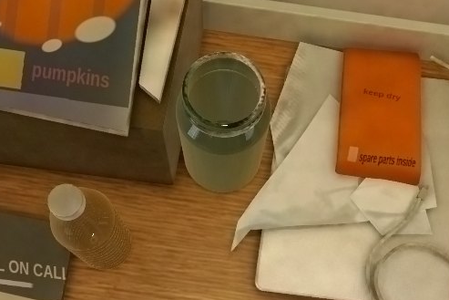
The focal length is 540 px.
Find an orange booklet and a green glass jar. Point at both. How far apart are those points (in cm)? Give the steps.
Orange booklet: pixel (368, 139), depth ≈ 62.1 cm
Green glass jar: pixel (212, 131), depth ≈ 47.9 cm
Difference across the image ≈ 17.5 cm
Depth difference = 62.1 - 47.9 = 14.2 cm
Total distance = √(difference across the image² + depth difference²) = √(17.5² + 14.2²) = 22.5 cm
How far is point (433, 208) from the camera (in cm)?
61.9
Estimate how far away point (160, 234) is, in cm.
61.8
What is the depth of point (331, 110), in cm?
64.5
